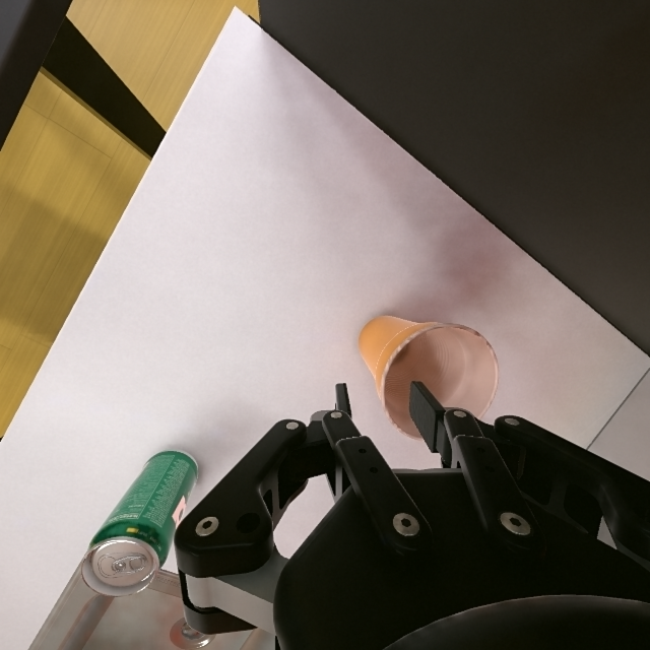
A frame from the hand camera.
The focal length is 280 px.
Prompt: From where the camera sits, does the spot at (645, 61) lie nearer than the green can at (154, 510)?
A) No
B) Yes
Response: B) Yes

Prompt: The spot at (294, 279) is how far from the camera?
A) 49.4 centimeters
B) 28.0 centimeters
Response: B) 28.0 centimeters

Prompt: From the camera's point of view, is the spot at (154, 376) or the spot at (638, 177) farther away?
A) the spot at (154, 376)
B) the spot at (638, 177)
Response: A) the spot at (154, 376)

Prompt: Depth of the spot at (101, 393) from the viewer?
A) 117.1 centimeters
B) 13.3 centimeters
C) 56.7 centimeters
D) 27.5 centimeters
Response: D) 27.5 centimeters

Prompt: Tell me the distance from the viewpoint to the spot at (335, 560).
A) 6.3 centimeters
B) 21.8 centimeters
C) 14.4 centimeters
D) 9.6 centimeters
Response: A) 6.3 centimeters

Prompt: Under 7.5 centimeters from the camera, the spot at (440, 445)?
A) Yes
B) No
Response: B) No

